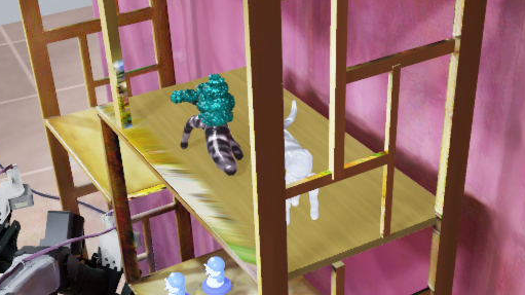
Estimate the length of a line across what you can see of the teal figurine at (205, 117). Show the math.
True size ≈ 9.6 cm
Edge pixels: (199, 84), (216, 166)
Size in pixels = √((216 − 199)² + (166 − 84)²) = 84 px
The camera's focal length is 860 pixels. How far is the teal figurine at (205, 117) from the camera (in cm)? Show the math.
Distance = focal length × true size / size in pixels = 860 × 9.6 / 84 = 98.3 cm
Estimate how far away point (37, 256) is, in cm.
124.5
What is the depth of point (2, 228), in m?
1.468
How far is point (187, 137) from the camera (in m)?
1.054
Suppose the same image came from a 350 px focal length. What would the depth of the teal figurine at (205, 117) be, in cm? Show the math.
Distance = focal length × true size / size in pixels = 350 × 9.6 / 84 = 40.0 cm
